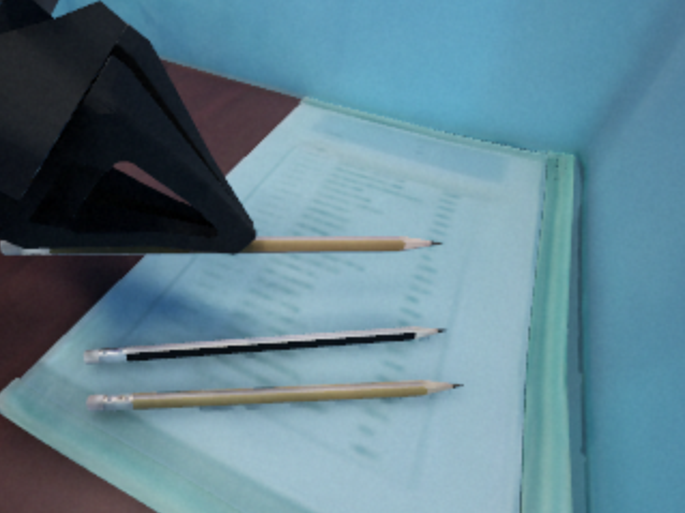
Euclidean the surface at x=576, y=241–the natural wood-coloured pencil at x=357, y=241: 187 mm.
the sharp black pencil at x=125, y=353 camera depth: 165 mm.
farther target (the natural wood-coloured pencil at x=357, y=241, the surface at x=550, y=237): The surface at x=550, y=237.
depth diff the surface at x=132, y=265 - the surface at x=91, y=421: 60 mm.
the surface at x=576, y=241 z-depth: 285 mm.
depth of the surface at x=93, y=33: 101 mm.
